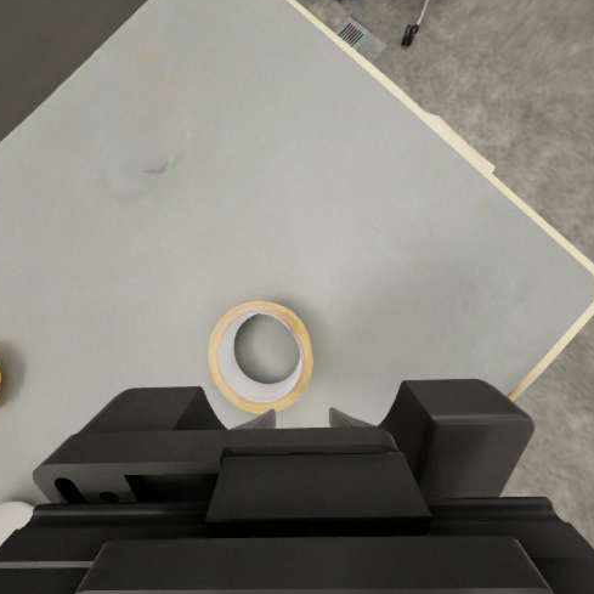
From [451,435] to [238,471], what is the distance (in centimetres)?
3.9

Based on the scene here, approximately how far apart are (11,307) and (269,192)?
0.32 m

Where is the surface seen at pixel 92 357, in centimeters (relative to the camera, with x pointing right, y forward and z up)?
(-22.8, 22.0, -6.8)

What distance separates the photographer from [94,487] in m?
0.03

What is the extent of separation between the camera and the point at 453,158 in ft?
0.74

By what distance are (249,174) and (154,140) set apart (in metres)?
0.12

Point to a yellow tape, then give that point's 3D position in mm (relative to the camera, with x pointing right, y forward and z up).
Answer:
[269, 397], at (-25, 181, -91)

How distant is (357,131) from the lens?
229 mm

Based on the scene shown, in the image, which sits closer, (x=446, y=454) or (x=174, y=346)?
(x=446, y=454)

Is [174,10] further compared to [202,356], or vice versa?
[174,10]

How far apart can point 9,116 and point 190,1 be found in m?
0.89

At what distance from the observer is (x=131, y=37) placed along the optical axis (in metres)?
0.24

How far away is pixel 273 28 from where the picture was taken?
0.24 m

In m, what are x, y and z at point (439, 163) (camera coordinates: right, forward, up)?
(0.158, 0.225, 0.148)

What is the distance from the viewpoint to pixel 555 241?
219 millimetres

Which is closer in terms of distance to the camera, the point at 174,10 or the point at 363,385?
the point at 363,385

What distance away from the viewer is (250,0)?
0.787ft

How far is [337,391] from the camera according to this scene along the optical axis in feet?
0.70
